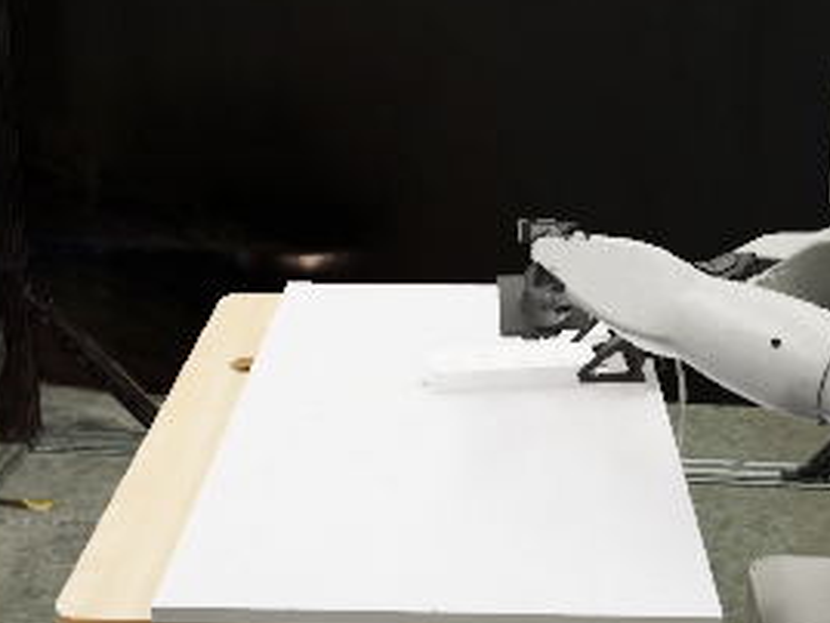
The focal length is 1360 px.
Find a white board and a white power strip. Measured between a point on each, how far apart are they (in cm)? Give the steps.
White board: pixel (587, 516), depth: about 135.3 cm
White power strip: pixel (529, 374), depth: about 162.4 cm
Offset across the image: about 10.6 cm
Depth offset = 162.4 - 135.3 = 27.1 cm
Distance = sqrt(offset across the image^2 + depth offset^2) = sqrt(10.6^2 + 27.1^2) = 29.1 cm
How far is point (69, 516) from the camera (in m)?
2.58
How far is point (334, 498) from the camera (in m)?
1.39
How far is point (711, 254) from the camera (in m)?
2.97
